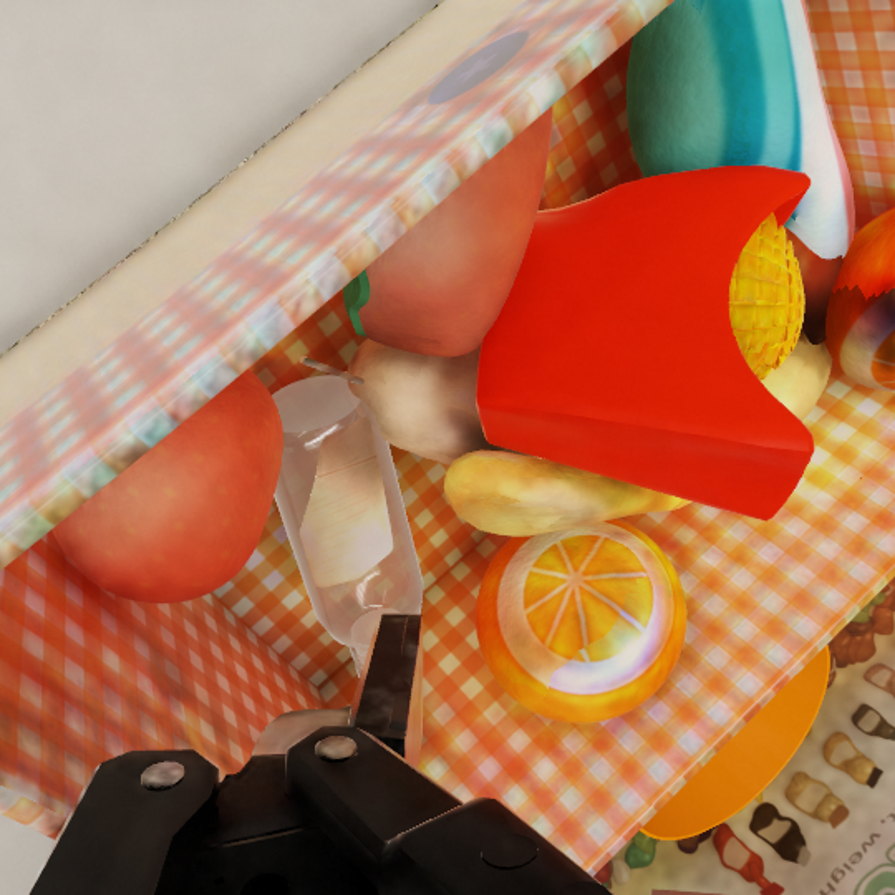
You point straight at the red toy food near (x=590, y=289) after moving 0.8 cm left and 5.1 cm up.
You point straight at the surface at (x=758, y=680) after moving 3.9 cm right and 4.8 cm down.
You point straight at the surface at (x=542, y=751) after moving 1.5 cm left and 7.1 cm down.
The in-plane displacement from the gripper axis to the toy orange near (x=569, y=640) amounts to 1.0 cm left and 3.3 cm down.
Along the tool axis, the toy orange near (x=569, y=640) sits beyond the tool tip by 6.8 cm.
